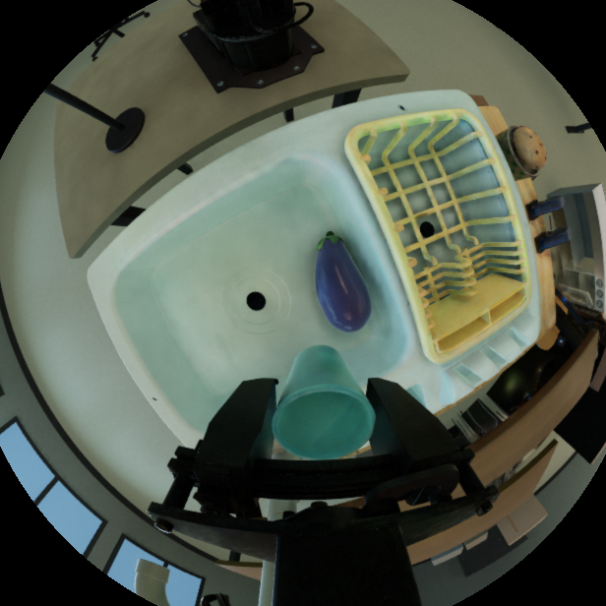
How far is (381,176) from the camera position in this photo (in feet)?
0.587

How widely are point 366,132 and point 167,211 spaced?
0.145 meters

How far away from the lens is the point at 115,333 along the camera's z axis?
156 millimetres

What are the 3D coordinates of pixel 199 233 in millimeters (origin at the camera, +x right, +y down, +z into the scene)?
(-92, -62, 186)

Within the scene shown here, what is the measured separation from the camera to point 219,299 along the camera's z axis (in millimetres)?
209

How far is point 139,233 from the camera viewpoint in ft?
0.455

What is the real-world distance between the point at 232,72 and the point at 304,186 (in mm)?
219

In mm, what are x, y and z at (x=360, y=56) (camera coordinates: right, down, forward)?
(78, -337, 180)

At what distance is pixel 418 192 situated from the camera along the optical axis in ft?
0.594

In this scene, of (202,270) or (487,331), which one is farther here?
(202,270)

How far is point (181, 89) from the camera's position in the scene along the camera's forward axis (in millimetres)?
191

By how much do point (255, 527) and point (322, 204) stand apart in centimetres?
20.6

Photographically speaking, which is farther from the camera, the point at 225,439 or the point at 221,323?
the point at 221,323

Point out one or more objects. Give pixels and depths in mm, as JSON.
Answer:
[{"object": "purple eggplant", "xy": [339, 305], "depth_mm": 165}, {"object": "toy kitchen", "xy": [565, 288], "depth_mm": 861}, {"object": "yellow dish rack", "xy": [473, 304], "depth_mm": 155}, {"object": "teal cup", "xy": [333, 402], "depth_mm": 120}]

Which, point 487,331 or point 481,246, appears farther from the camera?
point 481,246

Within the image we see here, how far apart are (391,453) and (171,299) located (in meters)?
0.225

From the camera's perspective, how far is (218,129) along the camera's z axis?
0.687ft

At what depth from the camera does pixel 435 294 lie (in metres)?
0.180
